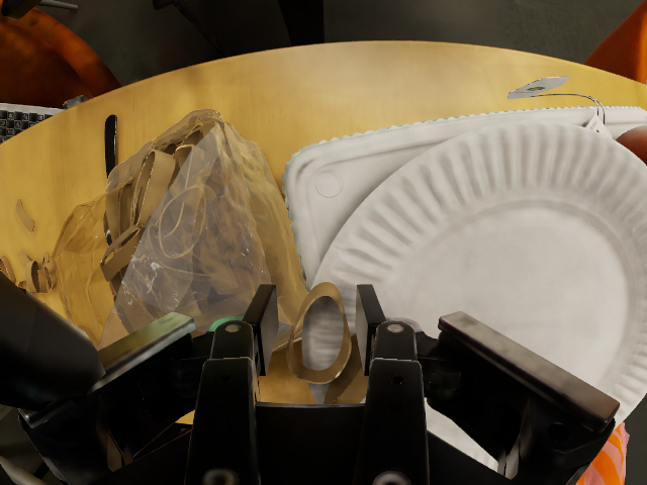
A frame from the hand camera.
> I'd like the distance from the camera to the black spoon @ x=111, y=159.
286 millimeters, roughly.
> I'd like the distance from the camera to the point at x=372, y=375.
63 millimeters, roughly.
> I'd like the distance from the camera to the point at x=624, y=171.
90 millimeters, roughly.
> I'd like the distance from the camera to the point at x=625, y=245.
105 millimeters, roughly.
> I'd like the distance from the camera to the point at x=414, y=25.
880 millimeters, roughly.
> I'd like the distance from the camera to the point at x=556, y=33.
842 millimeters, roughly.
